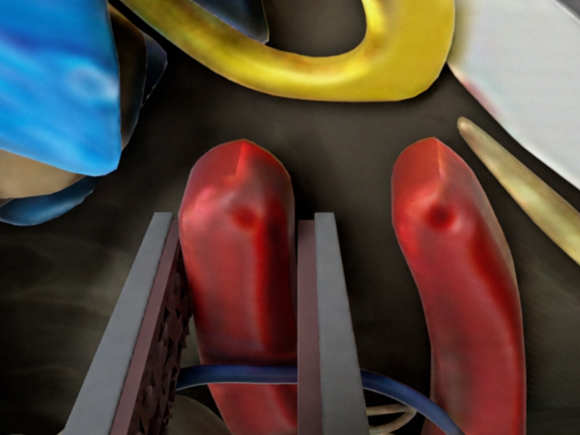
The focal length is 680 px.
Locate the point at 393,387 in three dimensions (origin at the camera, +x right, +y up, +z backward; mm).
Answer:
(20, -32, -128)

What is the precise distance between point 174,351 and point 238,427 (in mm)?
47

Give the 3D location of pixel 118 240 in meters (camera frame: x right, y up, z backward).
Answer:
(-0.039, -0.005, -0.153)

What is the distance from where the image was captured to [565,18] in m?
0.101

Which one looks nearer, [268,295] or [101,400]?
[101,400]

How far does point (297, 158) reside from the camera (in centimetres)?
13.2

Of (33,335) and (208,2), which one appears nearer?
(208,2)

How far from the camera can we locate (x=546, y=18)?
0.102 metres

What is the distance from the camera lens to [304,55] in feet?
0.374

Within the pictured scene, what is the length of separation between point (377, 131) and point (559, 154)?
0.032 metres

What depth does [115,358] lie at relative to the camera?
0.298 ft

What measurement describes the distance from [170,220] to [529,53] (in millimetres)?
66

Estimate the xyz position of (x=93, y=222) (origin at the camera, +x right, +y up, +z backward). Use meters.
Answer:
(-0.044, -0.001, -0.150)

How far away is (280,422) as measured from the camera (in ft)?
0.469

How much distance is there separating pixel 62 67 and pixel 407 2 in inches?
1.95

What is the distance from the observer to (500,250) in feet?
0.350

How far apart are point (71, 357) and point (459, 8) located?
136 mm

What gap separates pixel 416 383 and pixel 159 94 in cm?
9.8

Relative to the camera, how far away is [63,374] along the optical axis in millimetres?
189

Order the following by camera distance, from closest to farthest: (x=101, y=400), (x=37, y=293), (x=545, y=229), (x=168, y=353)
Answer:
1. (x=101, y=400)
2. (x=168, y=353)
3. (x=545, y=229)
4. (x=37, y=293)

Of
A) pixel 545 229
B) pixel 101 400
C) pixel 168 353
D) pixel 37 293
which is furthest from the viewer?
pixel 37 293

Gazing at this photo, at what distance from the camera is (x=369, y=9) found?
3.98 inches
